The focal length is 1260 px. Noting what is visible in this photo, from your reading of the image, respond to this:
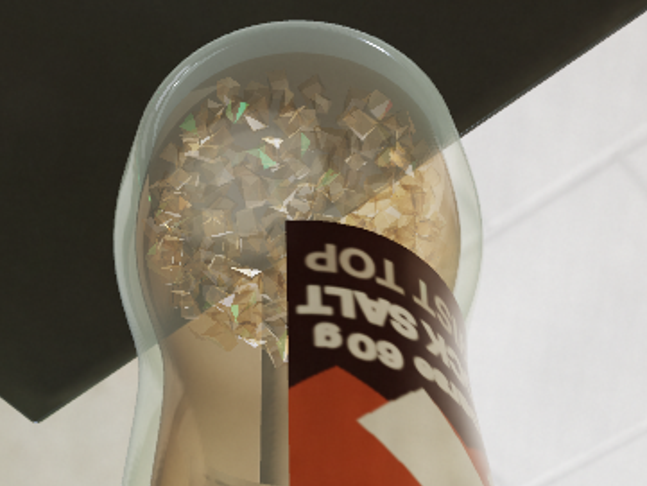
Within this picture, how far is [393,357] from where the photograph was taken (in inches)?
4.46

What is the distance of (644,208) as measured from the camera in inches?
45.61

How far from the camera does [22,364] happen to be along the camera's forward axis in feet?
0.878

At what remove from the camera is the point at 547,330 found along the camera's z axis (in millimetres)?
1239

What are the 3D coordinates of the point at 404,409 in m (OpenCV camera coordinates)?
(0.007, 0.014, 0.108)

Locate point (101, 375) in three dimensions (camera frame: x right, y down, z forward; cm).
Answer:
(-4.8, 2.8, 27.0)

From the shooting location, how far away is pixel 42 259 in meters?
0.251

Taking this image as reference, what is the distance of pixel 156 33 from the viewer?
0.731 feet

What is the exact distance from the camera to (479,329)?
4.052 feet

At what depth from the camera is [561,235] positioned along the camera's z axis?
117.3cm

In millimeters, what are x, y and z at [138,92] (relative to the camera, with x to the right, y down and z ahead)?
(-34, -28, 230)

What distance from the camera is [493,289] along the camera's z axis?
1207 millimetres
